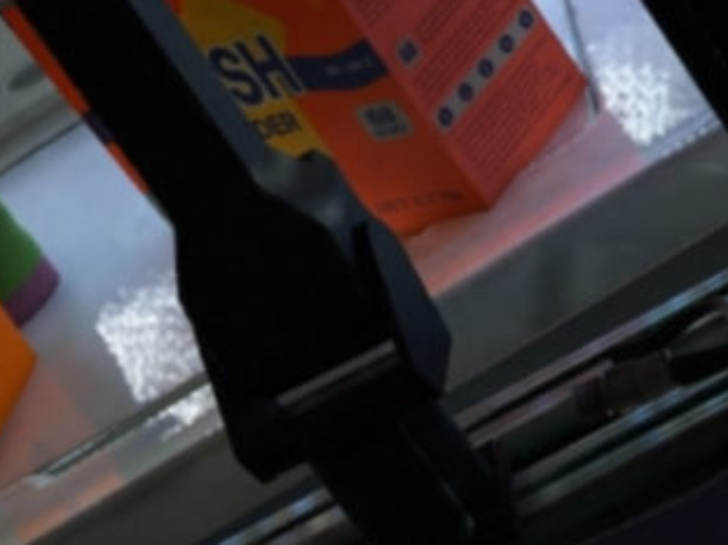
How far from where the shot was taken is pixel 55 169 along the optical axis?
2.189m

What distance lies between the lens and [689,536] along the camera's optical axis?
1.283 meters

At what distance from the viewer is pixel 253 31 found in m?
1.765

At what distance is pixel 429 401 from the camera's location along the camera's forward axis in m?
1.421

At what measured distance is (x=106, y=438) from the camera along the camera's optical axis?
6.011ft

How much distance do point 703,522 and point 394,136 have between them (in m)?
0.514

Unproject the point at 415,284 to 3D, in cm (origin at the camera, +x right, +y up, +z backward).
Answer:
(2.0, -0.5, -142.6)

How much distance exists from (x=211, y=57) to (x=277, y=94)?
0.038 meters

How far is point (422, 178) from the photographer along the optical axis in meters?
1.776

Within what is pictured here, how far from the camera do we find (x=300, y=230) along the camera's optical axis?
1.390m

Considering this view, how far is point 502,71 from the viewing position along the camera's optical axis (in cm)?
178.2

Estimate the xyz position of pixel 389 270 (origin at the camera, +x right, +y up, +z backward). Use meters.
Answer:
(0.010, 0.001, -1.408)

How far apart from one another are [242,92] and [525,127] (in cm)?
14.1

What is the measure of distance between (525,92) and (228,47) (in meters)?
0.147

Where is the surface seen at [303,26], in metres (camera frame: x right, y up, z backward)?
(-0.029, 0.118, -1.744)

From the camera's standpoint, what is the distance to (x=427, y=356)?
1.401 metres

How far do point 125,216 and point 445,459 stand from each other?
2.167 ft
